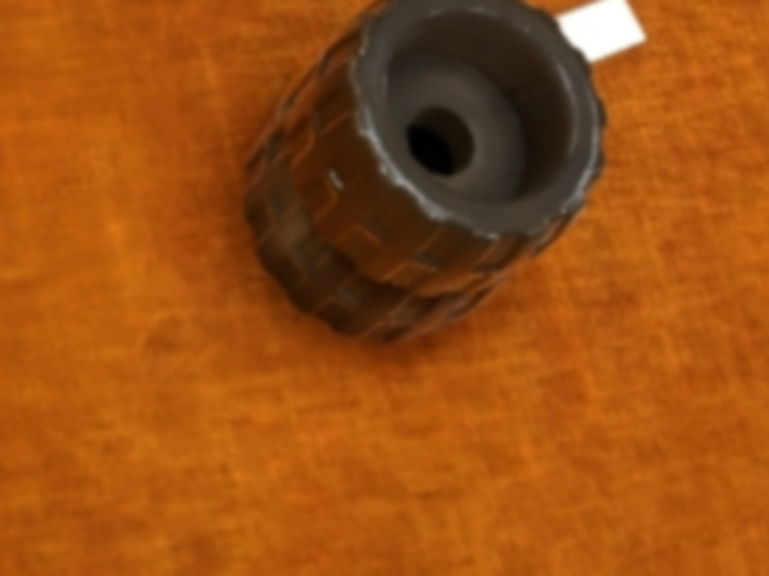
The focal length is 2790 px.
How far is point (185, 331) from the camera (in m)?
0.580
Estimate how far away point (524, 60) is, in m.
0.570
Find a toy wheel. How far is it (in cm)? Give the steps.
Position in the image: (543, 157)
Endpoints: (337, 245), (558, 24)
Size in the image = sqrt((558 - 337)^2 + (245 - 24)^2) = 313 px
Physical size ≈ 6.4 cm
Distance = focal length * physical size / size in the image = 2790 * 6.4 / 313 = 57.0 cm
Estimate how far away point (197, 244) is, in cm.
58.9
